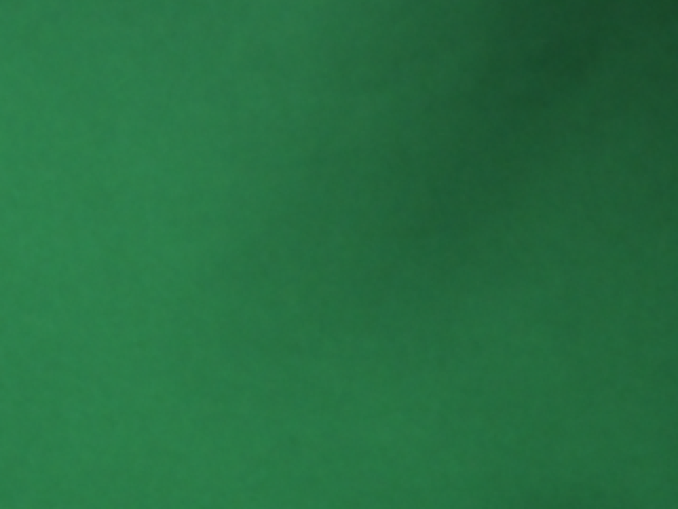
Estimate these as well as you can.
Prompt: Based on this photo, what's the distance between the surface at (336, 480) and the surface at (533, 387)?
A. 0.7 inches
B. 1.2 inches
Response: B

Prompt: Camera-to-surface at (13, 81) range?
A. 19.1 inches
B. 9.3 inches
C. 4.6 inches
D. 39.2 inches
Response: B

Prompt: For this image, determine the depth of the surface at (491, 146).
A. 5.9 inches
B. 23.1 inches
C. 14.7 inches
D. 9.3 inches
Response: D

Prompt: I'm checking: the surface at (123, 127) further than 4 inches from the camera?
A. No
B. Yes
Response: B

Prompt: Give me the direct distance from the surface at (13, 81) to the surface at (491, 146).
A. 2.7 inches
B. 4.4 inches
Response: A

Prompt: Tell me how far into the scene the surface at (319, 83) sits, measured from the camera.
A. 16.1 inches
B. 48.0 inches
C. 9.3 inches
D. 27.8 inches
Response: C

